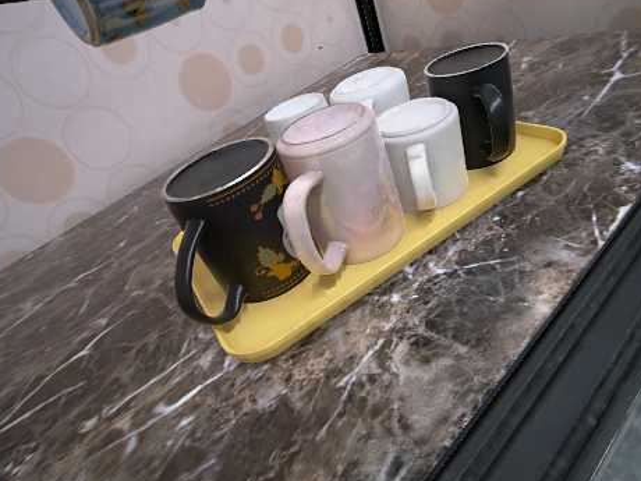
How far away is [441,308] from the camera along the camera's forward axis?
300mm

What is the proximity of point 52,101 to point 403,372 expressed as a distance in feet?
2.367

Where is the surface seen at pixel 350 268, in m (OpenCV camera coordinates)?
(0.028, 0.026, 0.372)

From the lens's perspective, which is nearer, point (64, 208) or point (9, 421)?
point (9, 421)

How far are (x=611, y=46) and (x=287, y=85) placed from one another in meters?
0.615

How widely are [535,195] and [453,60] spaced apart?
0.165m

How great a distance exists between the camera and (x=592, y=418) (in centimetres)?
21.2

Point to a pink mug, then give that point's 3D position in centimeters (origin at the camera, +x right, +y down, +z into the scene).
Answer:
(349, 194), at (2.4, -3.5, 33.2)

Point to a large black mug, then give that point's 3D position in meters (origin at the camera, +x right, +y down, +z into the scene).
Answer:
[223, 191], at (-0.070, -0.035, 0.317)

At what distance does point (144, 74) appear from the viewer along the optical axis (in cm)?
78.2

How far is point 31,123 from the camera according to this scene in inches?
27.56

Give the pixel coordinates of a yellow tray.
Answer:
(264, 339)

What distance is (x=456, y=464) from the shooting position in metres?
0.210

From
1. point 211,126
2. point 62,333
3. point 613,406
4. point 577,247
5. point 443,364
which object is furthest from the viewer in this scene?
point 211,126

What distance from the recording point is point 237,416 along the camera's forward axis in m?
0.289

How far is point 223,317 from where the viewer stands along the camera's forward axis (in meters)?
0.346

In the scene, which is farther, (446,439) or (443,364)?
(443,364)

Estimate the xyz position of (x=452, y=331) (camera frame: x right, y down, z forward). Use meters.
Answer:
(0.092, 0.063, 0.281)

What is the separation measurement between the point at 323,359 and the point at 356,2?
946mm

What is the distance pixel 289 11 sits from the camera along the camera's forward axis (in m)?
0.915
